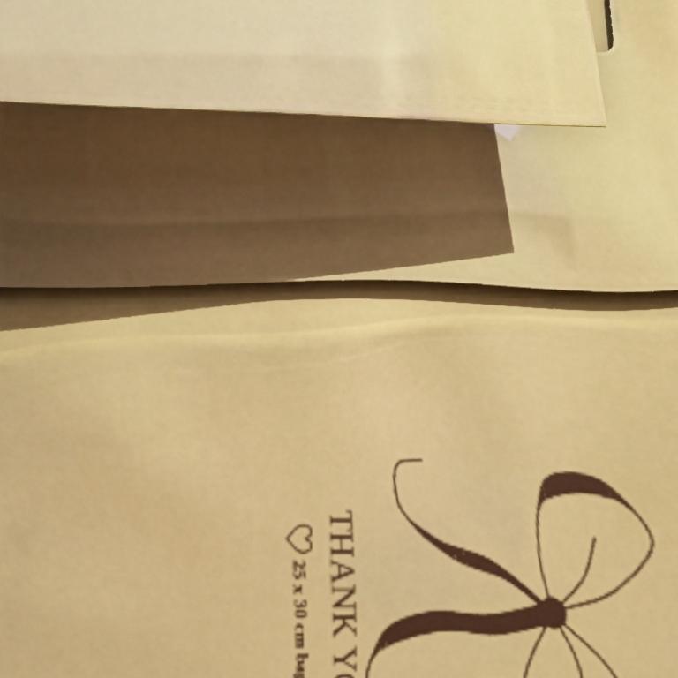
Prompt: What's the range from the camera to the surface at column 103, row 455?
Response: 43.9 cm.

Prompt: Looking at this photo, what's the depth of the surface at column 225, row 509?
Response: 43.6 cm.

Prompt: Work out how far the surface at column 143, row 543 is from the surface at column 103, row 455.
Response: 3.1 cm.

